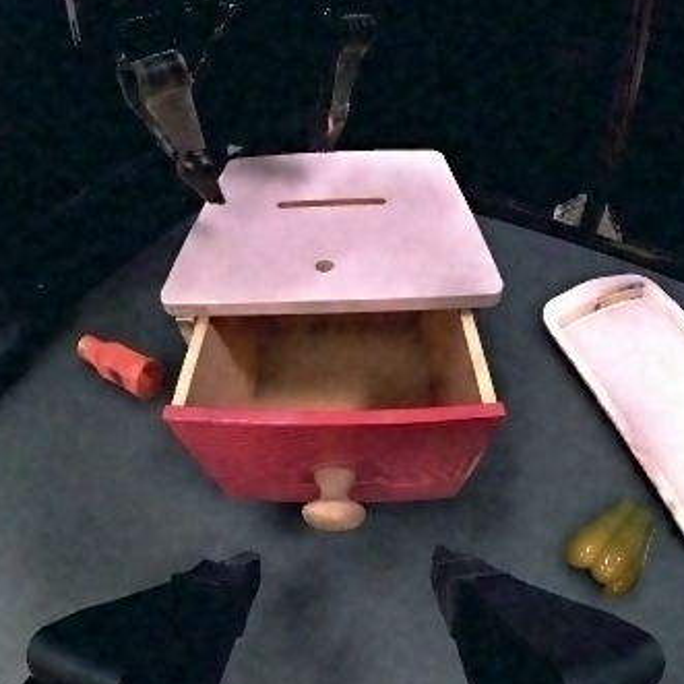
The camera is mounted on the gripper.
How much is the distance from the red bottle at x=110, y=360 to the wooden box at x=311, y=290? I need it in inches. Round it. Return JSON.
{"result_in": 7}
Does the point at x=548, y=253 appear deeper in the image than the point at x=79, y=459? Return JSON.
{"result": true}
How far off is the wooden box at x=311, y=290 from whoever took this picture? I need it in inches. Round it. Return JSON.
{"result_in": 6}
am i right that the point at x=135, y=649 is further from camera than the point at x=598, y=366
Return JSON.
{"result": false}
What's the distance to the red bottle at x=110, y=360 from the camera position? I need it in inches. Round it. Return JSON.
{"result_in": 10}
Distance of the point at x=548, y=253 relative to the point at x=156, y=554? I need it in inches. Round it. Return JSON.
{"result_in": 15}
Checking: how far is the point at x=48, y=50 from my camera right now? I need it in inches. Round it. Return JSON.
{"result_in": 12}
